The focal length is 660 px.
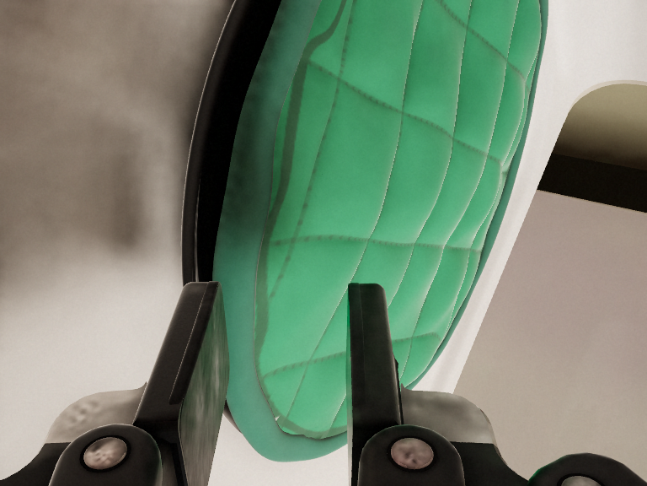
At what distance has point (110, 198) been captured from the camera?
0.126 meters

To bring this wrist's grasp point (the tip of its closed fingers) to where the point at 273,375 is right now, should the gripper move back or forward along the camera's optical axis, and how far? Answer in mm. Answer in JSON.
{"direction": "forward", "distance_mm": 42}

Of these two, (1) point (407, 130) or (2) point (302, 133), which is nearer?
(2) point (302, 133)

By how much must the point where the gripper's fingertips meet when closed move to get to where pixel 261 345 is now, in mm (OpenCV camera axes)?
(-7, 8, 30)

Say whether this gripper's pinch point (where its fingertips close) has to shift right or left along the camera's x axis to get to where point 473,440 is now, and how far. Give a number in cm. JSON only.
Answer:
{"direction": "right", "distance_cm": 2.7}

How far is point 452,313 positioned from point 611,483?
0.647 feet

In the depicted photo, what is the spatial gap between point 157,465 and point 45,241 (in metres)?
0.056

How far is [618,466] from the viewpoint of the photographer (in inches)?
2.97

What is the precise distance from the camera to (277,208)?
138 mm

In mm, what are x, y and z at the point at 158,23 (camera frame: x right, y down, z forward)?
(-31, -42, 125)

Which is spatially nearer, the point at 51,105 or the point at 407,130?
the point at 51,105

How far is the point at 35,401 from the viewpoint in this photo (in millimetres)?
124

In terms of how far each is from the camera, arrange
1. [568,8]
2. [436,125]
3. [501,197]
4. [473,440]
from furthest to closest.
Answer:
[568,8] > [501,197] > [436,125] > [473,440]

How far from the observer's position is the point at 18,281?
114 mm

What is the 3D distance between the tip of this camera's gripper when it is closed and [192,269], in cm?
3.4

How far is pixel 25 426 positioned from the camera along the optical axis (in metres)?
0.124

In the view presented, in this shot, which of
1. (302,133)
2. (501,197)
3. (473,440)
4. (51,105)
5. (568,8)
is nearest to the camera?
(473,440)

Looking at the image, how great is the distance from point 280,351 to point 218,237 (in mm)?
41

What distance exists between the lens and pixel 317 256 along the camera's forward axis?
0.504 feet

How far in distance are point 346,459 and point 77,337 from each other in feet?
0.511

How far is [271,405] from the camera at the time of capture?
0.171 meters

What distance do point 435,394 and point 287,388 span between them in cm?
8.5

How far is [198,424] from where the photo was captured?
0.097 m

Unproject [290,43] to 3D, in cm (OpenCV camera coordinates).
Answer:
(-0.6, -3.8, 12.7)

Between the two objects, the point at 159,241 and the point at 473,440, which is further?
the point at 159,241

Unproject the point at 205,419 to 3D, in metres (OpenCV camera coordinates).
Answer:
(-0.018, 0.027, 0.102)

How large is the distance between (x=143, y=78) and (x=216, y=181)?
28 mm
